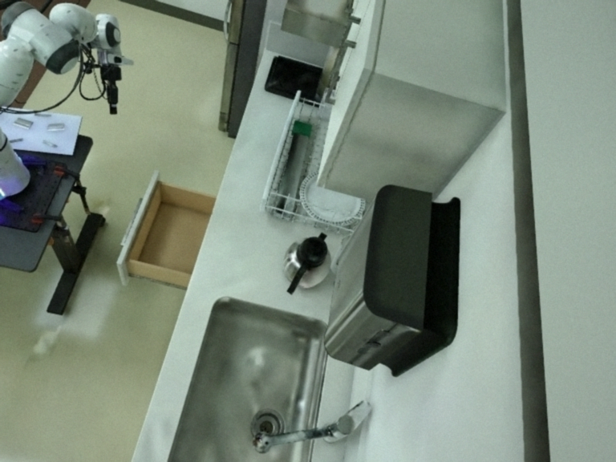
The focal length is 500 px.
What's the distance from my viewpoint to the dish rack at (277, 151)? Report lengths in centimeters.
191
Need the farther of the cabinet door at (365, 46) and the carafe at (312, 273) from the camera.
carafe
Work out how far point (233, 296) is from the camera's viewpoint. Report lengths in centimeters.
174
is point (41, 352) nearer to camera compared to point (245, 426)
nope
